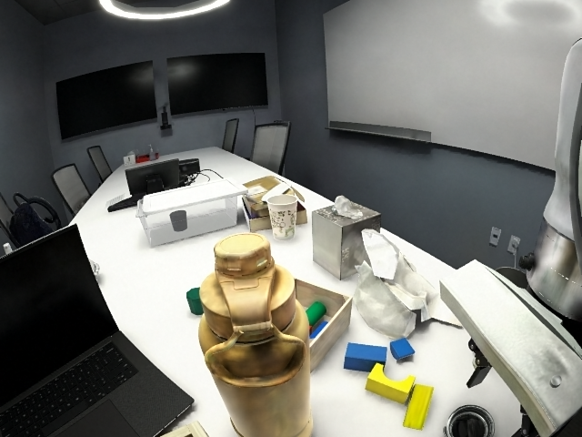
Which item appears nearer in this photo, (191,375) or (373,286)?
(191,375)

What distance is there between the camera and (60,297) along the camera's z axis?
313mm

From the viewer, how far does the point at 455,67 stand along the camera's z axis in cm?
123.0

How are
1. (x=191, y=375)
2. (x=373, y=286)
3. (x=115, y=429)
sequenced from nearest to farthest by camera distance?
(x=115, y=429) < (x=191, y=375) < (x=373, y=286)

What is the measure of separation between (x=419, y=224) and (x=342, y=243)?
5.128 feet

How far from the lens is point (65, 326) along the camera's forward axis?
12.64 inches

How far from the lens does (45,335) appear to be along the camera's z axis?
287 mm

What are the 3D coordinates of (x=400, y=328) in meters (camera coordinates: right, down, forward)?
(0.179, 0.179, 0.400)

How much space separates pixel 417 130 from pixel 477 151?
0.46 metres

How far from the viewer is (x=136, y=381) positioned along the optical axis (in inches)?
12.36

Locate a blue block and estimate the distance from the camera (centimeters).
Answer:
(366,354), 34.9 centimeters

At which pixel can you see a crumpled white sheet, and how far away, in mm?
(378, 306), 438 mm

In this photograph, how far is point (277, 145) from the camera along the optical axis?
5.946 feet

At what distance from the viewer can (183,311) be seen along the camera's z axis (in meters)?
0.50

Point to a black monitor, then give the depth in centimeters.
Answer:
[156,177], 115.8 centimeters

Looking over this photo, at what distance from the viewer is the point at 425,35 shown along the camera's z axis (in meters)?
1.32

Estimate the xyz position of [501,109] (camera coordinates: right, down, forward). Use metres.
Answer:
(1.101, -0.568, 1.057)

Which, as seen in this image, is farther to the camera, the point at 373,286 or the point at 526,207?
the point at 526,207

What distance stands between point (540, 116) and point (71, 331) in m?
1.79

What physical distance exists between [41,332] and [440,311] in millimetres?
690
